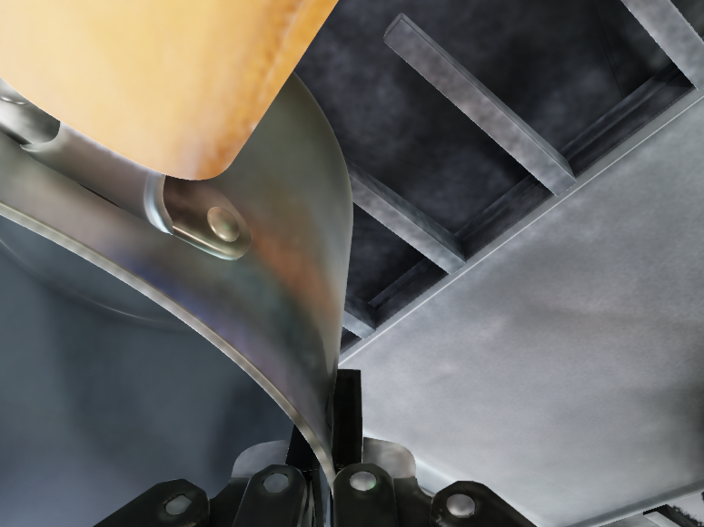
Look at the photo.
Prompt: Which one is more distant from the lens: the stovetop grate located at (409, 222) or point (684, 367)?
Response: Point (684, 367).

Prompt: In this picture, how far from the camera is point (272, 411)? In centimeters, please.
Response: About 21.6 cm.

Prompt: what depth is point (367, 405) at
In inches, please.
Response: About 12.7 in.

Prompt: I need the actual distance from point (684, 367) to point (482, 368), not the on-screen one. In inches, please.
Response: About 3.8 in.

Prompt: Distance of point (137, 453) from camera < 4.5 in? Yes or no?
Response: No.

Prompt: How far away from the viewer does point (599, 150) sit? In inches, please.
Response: About 8.1 in.

